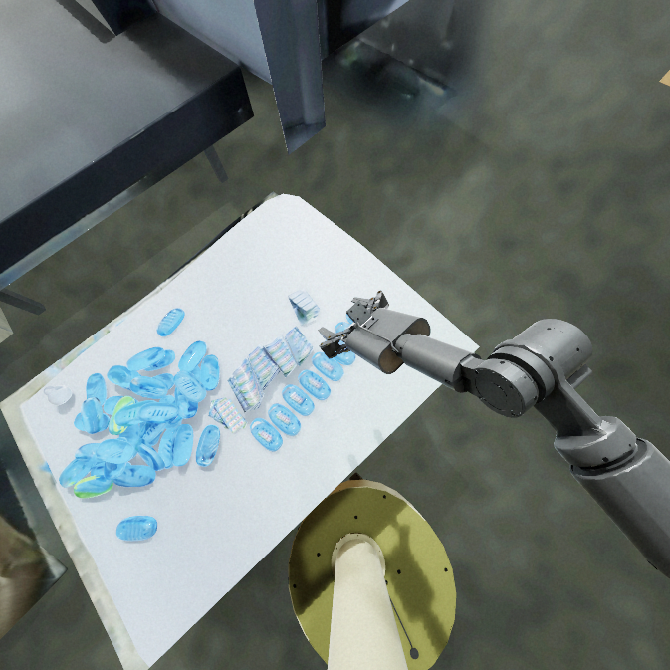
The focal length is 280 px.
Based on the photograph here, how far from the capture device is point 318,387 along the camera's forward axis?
81.4 cm

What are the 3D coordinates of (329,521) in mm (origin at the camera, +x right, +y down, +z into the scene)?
(-27, 707, 1018)

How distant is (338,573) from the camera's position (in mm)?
797

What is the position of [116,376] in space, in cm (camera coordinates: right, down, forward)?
(-69.9, 14.0, 84.5)

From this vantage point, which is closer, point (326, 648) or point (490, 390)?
point (490, 390)

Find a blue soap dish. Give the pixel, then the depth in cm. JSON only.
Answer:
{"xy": [208, 434], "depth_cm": 79.5}

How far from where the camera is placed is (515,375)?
259mm

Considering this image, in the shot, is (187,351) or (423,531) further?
(423,531)

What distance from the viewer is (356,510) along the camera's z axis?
3.373 feet

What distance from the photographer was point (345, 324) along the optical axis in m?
0.880

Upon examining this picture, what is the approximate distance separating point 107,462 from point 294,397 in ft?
1.817

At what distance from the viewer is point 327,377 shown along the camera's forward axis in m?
0.840

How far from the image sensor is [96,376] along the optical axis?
0.861 meters

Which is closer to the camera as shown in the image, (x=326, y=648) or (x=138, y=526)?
(x=138, y=526)

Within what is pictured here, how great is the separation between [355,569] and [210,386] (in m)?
0.677

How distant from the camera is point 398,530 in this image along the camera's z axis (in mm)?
1004

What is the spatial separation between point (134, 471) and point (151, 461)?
0.061 metres

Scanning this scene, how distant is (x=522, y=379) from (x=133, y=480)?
949 millimetres
